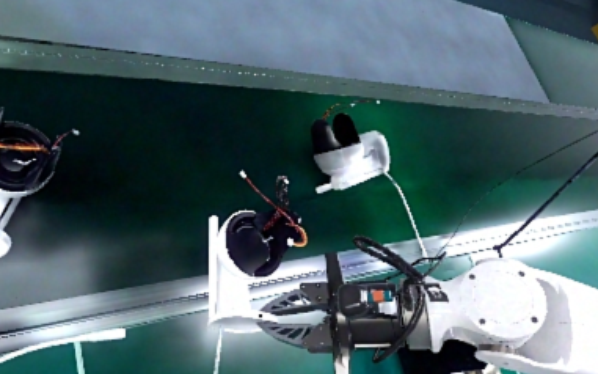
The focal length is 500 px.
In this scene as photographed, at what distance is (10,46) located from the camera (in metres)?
0.637

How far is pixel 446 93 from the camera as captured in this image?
1394 millimetres

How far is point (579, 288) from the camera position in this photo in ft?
1.956

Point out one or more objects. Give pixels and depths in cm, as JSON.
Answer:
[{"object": "white holder", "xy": [222, 289], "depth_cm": 65.4}]

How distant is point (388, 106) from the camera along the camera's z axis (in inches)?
47.17

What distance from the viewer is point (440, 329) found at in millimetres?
555

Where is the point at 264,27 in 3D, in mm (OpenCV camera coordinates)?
(-71, -328, 1015)

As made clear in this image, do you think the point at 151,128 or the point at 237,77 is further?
the point at 237,77

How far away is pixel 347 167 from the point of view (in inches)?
35.80

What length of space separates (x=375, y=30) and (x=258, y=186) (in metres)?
0.655

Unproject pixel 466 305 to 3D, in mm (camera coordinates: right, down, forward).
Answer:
(163, 116, 546)

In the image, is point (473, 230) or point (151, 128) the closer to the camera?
point (151, 128)

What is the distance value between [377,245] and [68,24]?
551 millimetres

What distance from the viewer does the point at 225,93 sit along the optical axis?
877mm

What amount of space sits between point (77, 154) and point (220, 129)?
0.257 meters

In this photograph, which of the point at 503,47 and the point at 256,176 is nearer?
the point at 256,176

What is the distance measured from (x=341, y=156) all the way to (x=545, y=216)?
0.809 meters

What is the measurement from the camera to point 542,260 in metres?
1.343
